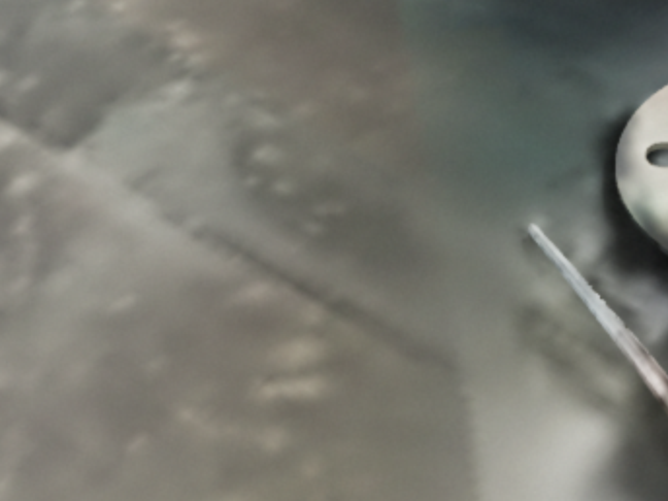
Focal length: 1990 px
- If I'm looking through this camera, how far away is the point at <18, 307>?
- about 56.1 cm
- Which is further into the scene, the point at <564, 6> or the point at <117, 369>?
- the point at <564, 6>
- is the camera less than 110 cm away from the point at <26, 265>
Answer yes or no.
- yes
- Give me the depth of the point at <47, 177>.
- about 59.7 cm
